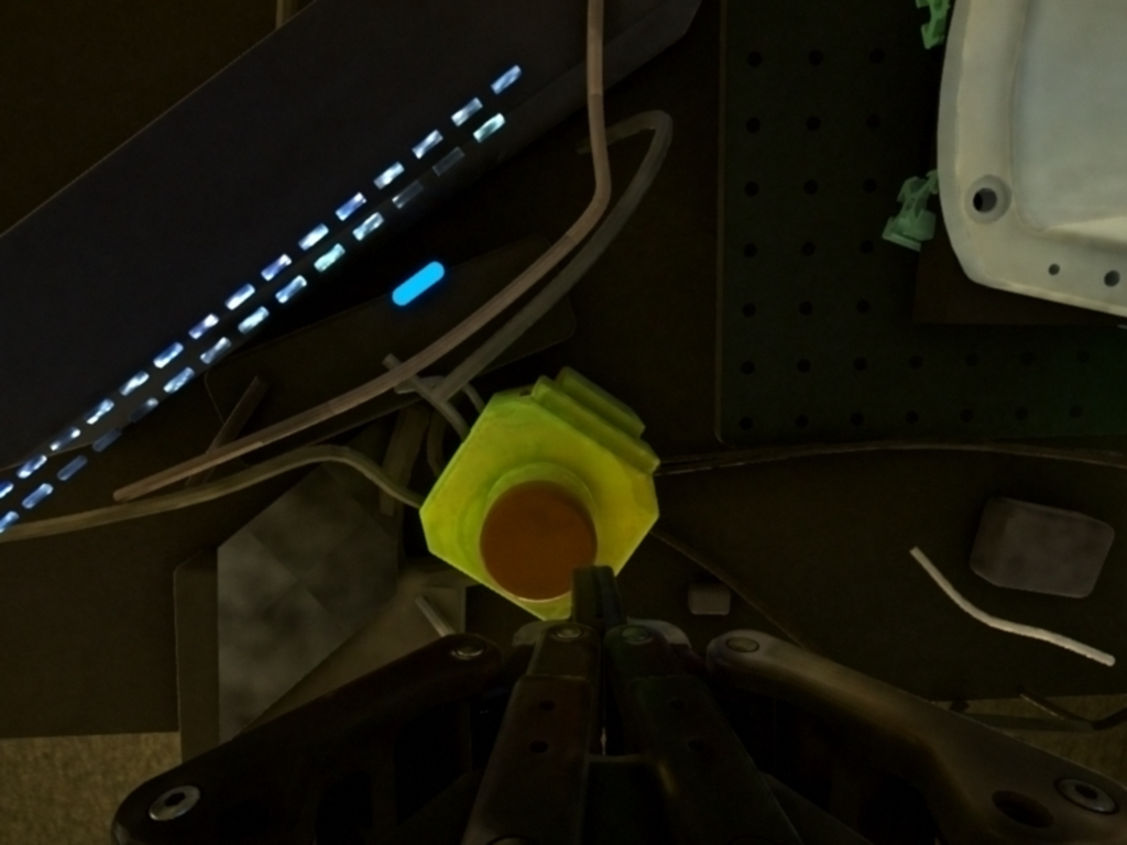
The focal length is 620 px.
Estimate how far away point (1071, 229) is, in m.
0.22
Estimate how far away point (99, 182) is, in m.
0.21
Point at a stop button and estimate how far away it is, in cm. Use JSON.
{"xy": [554, 465], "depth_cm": 23.0}
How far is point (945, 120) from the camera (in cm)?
22.2
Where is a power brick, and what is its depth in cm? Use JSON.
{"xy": [1042, 558], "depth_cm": 29.3}
